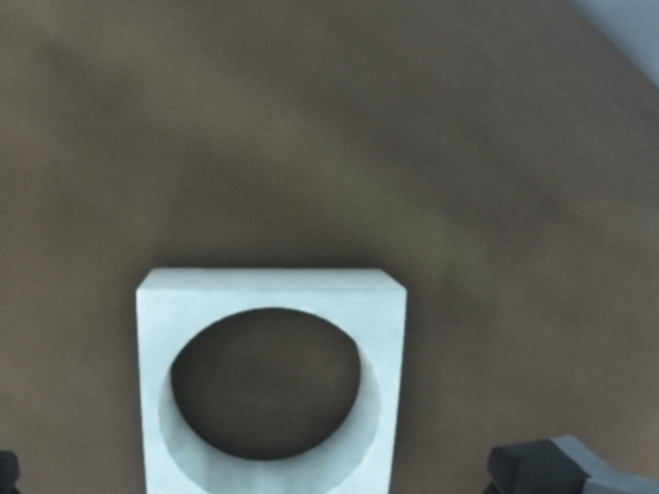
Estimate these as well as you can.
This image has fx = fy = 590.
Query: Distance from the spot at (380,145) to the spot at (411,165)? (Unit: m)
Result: 0.008m.
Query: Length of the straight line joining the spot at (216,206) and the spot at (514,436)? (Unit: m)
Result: 0.089m.
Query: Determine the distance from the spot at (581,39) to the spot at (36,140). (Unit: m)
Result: 0.122m.
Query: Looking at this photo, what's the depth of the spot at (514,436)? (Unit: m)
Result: 0.135m.
